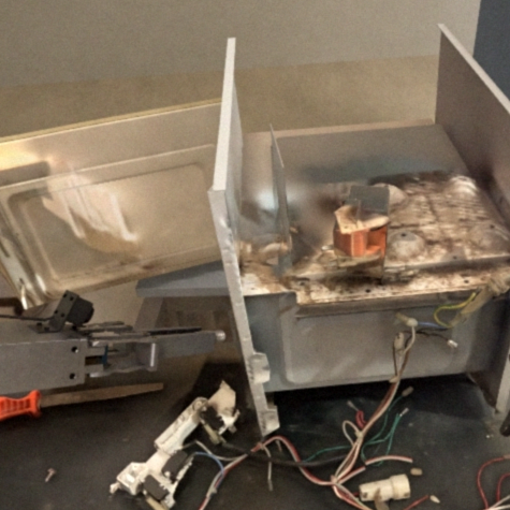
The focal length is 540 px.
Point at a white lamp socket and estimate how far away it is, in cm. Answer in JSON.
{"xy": [376, 489], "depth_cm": 53.2}
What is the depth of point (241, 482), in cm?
56.2
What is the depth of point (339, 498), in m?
0.545
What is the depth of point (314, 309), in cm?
46.2
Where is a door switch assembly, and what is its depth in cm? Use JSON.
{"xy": [168, 466], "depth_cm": 55.0}
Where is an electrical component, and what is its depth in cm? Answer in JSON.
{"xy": [355, 248], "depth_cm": 42.0}
